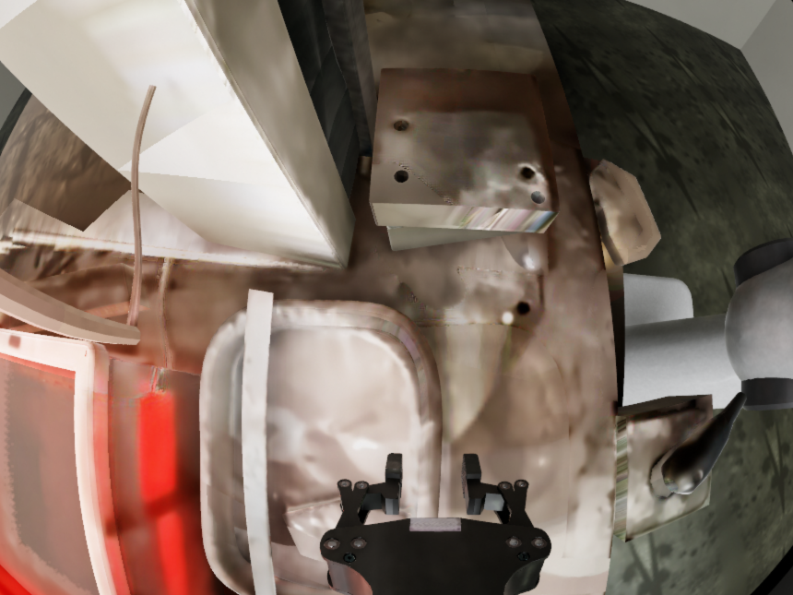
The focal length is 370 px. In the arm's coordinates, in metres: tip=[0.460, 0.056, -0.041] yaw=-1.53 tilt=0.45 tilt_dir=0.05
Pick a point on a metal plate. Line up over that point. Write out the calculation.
Metal plate: pixel (455, 171)
Where the gripper would land: (432, 468)
Offset right in the picture ≈ 0.012 m
Offset up in the picture ≈ 0.169 m
Picture right, in the arm's axes = (cos(yaw), sin(yaw)) = (cos(-1.53), sin(-1.53)) = (0.041, -0.999)
Picture up, in the arm's axes = (-sin(yaw), cos(yaw)) = (0.999, 0.041)
Move = offset right * picture right + offset up * picture up = 0.012 * (0.041, -0.999) + 0.169 * (0.999, 0.041) = (0.169, -0.005) m
Target = tip + move = (0.460, 0.056) + (0.169, -0.005) = (0.629, 0.051) m
Distance to move = sqrt(0.169^2 + (-0.005)^2) = 0.169 m
Lined up before the move (within 0.02 m)? 0.169 >= 0.02, so no
